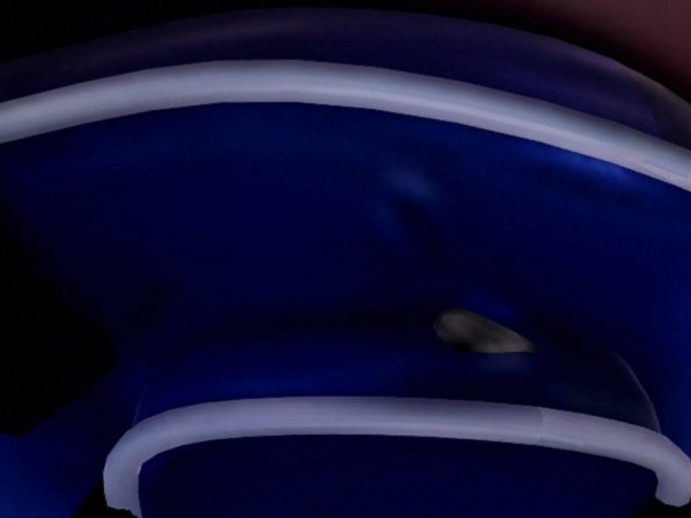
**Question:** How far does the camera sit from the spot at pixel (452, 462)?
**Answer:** Depth: 3.5 inches.

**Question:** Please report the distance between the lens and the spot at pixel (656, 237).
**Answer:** That's 3.3 inches.

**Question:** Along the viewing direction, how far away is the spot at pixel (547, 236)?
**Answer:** Roughly 3.3 inches.

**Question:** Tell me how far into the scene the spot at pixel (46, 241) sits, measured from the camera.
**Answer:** Depth: 3.3 inches.

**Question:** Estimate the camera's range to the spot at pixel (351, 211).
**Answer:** About 3.2 inches.

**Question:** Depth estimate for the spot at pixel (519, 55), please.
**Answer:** Its depth is about 3.3 inches.

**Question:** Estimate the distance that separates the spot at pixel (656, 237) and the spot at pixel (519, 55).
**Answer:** About 1.1 inches.

